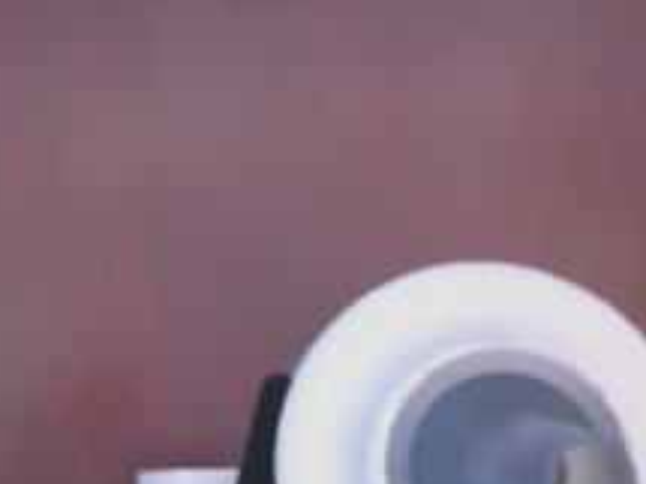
What's the depth to pixel column 557, row 199 (cm)? Roughly is fine. Number only.
Answer:
40
Checking: how far is pixel column 557, row 199 from pixel column 262, row 1 (cm)? Roughly is fine. Number only.
Answer:
9
Guess how far pixel column 365, row 275 is from the lens. Report lengths in cm. Roughly is fine. Number only.
Answer:
40
